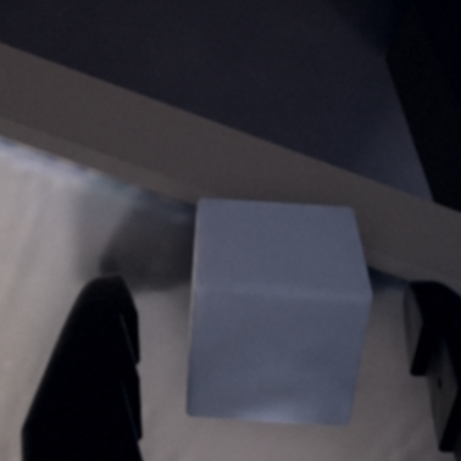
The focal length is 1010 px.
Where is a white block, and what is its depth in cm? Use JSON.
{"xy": [276, 317], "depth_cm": 11.2}
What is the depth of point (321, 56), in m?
0.928
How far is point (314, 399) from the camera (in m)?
0.118
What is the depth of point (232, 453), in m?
0.149
